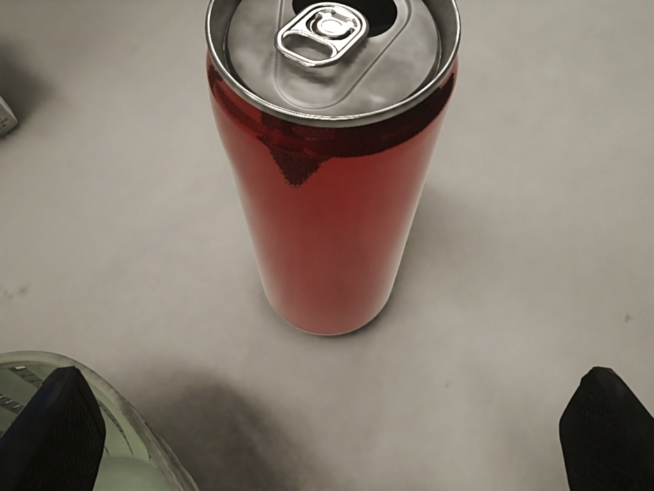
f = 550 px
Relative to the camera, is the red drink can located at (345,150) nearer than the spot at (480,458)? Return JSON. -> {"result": true}
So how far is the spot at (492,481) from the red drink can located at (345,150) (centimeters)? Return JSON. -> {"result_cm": 16.2}
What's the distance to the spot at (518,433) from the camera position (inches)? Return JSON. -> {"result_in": 8.7}
